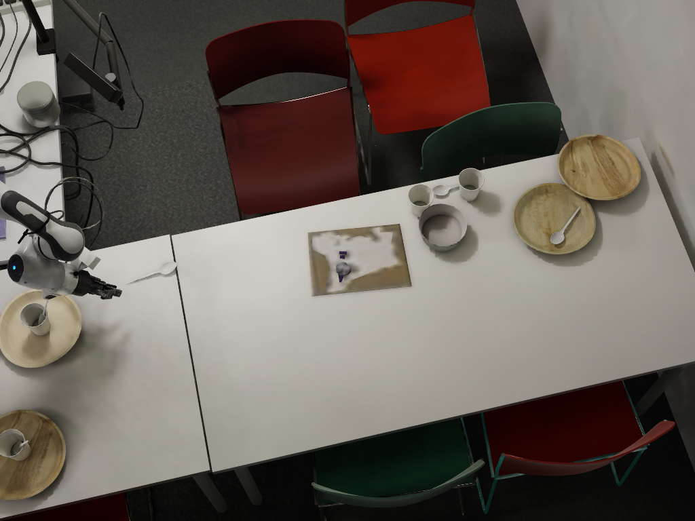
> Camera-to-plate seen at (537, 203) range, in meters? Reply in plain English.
3.08 m, roughly.
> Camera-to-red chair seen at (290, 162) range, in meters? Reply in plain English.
3.52 m, roughly.
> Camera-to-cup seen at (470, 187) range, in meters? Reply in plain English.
3.10 m, roughly.
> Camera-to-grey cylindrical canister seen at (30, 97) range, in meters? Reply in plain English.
3.14 m, roughly.
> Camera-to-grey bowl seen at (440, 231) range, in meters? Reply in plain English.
3.04 m, roughly.
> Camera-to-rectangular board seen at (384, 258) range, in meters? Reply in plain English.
3.01 m, roughly.
